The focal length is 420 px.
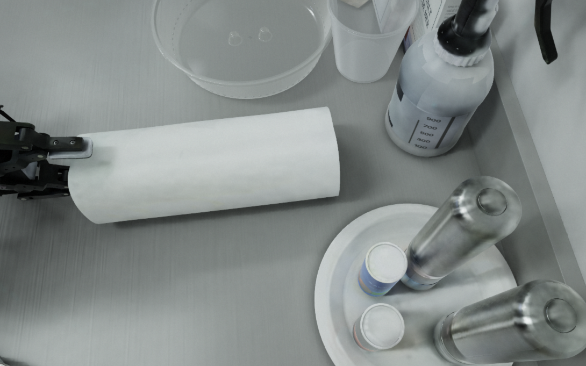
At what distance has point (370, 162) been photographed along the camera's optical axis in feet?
1.795

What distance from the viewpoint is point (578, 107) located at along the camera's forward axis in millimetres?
366

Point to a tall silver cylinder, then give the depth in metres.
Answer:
(467,228), 0.291 metres

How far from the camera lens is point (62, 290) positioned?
49.9cm

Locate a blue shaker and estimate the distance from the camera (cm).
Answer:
(380, 262), 40.5 cm

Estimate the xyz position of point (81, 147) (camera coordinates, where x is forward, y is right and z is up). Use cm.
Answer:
(42.6, -20.9, 3.5)

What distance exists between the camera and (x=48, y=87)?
0.616 metres

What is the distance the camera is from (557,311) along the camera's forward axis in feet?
0.844

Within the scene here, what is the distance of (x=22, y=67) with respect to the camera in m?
0.633

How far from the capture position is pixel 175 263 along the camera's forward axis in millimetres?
505

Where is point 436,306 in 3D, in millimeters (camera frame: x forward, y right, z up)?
(469, 163, -140)

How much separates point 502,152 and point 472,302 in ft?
0.576

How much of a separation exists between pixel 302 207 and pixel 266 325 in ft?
0.482

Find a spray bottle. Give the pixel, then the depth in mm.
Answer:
[424, 119], 473 mm

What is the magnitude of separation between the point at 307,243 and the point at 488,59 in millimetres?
285

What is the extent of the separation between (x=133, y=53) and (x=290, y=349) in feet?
1.559

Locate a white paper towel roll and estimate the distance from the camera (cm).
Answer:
[191,153], 45.1 cm

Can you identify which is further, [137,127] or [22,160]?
[137,127]

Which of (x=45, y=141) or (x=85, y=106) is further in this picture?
(x=85, y=106)

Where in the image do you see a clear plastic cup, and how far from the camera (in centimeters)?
(385, 7), 56.8 centimeters

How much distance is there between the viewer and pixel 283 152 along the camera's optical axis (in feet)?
1.465

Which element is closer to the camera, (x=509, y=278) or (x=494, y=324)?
(x=494, y=324)
